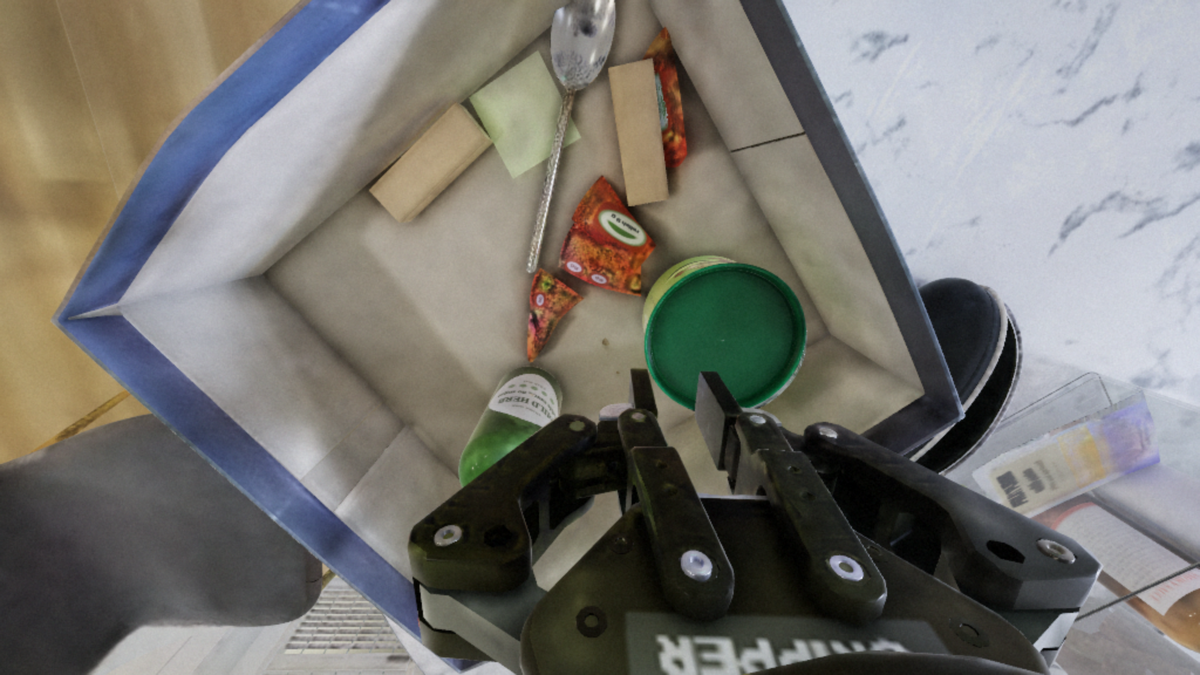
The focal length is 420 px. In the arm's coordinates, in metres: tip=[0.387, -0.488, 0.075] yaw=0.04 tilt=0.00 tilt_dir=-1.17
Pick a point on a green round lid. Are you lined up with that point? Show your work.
Green round lid: at (682, 338)
Spot straight below the gripper: (652, 340)
Offset right in the picture ≈ 0.016 m
Offset up in the picture ≈ 0.002 m
Picture right, in the arm's axes = (cos(yaw), sin(yaw)) = (cos(0.04), sin(0.04)) = (0.999, 0.040)
Picture up, in the arm's axes = (-sin(yaw), cos(yaw)) = (-0.040, 0.999)
Move = offset right × picture right + offset up × picture up = 0.016 × (0.999, 0.040) + 0.002 × (-0.040, 0.999) = (0.016, 0.003) m
Target = tip + move = (0.387, -0.488) + (0.016, 0.003) = (0.403, -0.485) m
Length of the move = √(0.016² + 0.003²) = 0.016 m
Lined up (within 0.02 m)? 0.016 < 0.02, so yes
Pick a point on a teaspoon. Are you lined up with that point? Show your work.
Teaspoon: at (575, 48)
Spot straight below the gripper: (652, 340)
Offset right in the picture ≈ -0.048 m
Offset up in the picture ≈ 0.155 m
Picture right, in the arm's axes = (cos(yaw), sin(yaw)) = (cos(0.04), sin(0.04)) = (0.999, 0.040)
Picture up, in the arm's axes = (-sin(yaw), cos(yaw)) = (-0.040, 0.999)
Move = offset right × picture right + offset up × picture up = -0.048 × (0.999, 0.040) + 0.155 × (-0.040, 0.999) = (-0.054, 0.153) m
Target = tip + move = (0.387, -0.488) + (-0.054, 0.153) = (0.333, -0.335) m
Length of the move = √((-0.054)² + 0.153²) = 0.162 m
Lined up (within 0.02 m)? 0.162 ≥ 0.02, so no
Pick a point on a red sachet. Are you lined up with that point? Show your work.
Red sachet: at (553, 302)
Spot straight below the gripper: (652, 340)
Offset right in the picture ≈ -0.061 m
Offset up in the picture ≈ 0.004 m
Picture right, in the arm's axes = (cos(yaw), sin(yaw)) = (cos(0.04), sin(0.04)) = (0.999, 0.040)
Picture up, in the arm's axes = (-sin(yaw), cos(yaw)) = (-0.040, 0.999)
Move = offset right × picture right + offset up × picture up = -0.061 × (0.999, 0.040) + 0.004 × (-0.040, 0.999) = (-0.061, 0.002) m
Target = tip + move = (0.387, -0.488) + (-0.061, 0.002) = (0.326, -0.486) m
Length of the move = √((-0.061)² + 0.002²) = 0.061 m
Lined up (within 0.02 m)? 0.061 ≥ 0.02, so no
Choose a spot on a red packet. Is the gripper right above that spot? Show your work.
Red packet: at (604, 264)
Spot straight below the gripper: (652, 340)
Offset right in the picture ≈ -0.028 m
Offset up in the picture ≈ 0.032 m
Picture right, in the arm's axes = (cos(yaw), sin(yaw)) = (cos(0.04), sin(0.04)) = (0.999, 0.040)
Picture up, in the arm's axes = (-sin(yaw), cos(yaw)) = (-0.040, 0.999)
Move = offset right × picture right + offset up × picture up = -0.028 × (0.999, 0.040) + 0.032 × (-0.040, 0.999) = (-0.029, 0.031) m
Target = tip + move = (0.387, -0.488) + (-0.029, 0.031) = (0.358, -0.457) m
Length of the move = √((-0.029)² + 0.031²) = 0.042 m
Lined up (within 0.02 m)? 0.042 ≥ 0.02, so no
